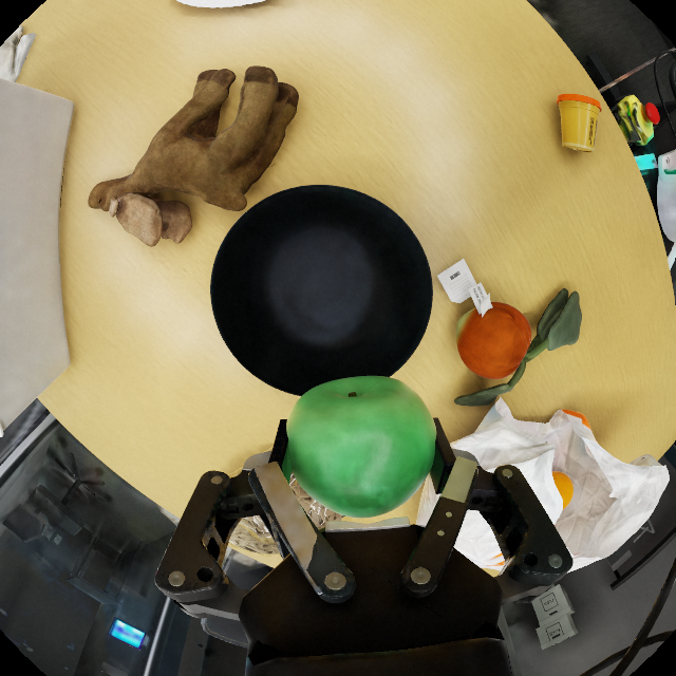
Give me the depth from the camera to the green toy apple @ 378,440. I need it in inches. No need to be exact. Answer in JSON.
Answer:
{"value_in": 5}
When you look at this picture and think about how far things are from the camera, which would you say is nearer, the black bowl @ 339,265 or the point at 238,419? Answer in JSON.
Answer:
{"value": "black bowl @ 339,265"}
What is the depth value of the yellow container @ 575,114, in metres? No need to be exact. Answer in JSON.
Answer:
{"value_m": 0.18}
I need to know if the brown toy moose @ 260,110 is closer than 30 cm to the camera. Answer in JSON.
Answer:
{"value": true}
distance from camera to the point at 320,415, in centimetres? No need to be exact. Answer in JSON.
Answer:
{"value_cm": 13}
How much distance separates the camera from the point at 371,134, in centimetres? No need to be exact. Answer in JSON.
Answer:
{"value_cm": 23}
